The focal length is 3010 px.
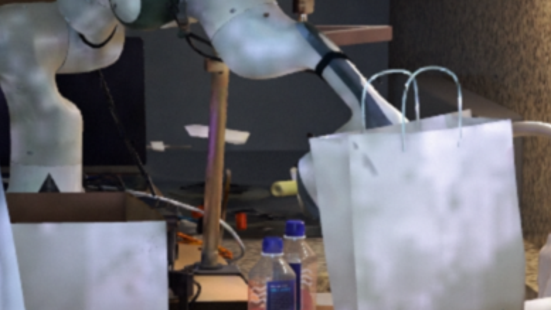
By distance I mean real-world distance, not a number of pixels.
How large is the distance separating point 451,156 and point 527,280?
1.182 meters

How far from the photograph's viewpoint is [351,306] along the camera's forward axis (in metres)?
4.096

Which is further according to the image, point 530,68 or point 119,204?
point 530,68

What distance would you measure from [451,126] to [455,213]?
0.410 ft

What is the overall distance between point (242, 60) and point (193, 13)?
0.387 ft

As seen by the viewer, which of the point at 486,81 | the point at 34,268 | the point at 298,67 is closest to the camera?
the point at 34,268

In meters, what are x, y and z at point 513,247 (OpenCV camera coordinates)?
(0.319, 0.123, 4.045)

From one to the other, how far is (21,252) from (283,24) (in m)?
0.544

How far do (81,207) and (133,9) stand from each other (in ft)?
0.965

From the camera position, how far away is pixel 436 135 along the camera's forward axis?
4.003m

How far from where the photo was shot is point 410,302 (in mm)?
4023

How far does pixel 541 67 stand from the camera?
5.483m

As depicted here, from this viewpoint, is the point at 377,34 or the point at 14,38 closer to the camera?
the point at 14,38

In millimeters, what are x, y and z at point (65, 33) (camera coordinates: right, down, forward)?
(-320, -186, 4599)

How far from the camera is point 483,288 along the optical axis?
13.273 feet

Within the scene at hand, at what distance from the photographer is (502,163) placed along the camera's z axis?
401.6cm

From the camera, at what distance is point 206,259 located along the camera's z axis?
190.39 inches

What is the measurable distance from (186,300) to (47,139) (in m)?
0.326

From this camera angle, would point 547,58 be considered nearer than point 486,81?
Yes

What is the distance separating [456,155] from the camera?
4.009 m

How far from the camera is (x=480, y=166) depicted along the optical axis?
4.014m

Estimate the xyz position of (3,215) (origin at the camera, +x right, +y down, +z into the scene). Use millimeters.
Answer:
(-314, 70, 3476)

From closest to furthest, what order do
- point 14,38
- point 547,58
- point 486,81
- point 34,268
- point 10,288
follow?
point 10,288, point 34,268, point 14,38, point 547,58, point 486,81
